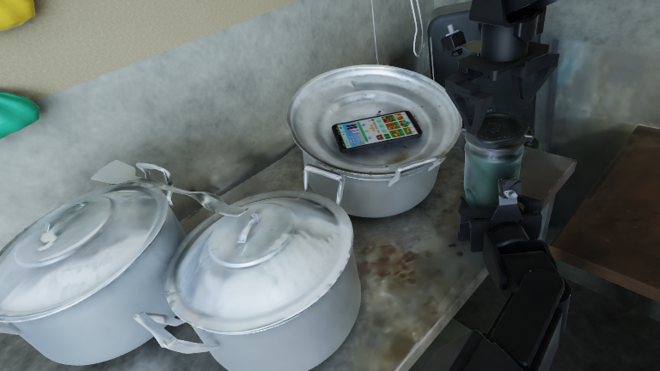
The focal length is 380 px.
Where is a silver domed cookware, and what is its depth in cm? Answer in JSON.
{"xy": [262, 268], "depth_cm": 46.9}
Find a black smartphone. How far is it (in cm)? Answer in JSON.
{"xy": [351, 138], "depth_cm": 73.5}
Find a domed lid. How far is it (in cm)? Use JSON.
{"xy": [124, 220], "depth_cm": 54.6}
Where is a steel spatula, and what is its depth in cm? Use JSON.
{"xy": [118, 167], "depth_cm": 71.4}
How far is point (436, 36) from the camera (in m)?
1.082
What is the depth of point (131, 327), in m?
0.527
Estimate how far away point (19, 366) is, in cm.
63.7
